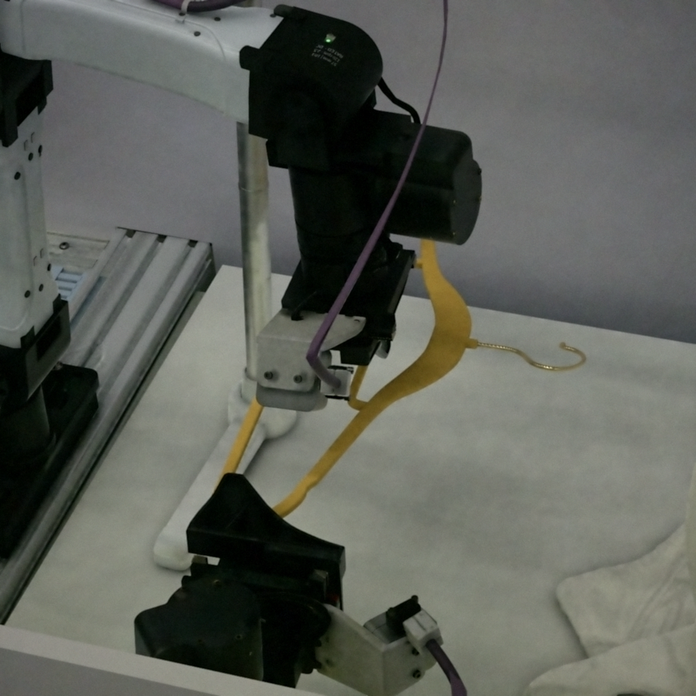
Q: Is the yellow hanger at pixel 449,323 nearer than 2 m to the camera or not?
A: Yes.
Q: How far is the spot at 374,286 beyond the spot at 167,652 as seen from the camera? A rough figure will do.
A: 0.2 m.
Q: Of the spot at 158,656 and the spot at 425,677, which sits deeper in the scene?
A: The spot at 425,677.
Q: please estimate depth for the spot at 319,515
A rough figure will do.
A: 1.8 m.
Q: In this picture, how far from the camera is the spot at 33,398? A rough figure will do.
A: 1.7 m.
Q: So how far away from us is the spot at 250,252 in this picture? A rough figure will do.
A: 1.7 m.
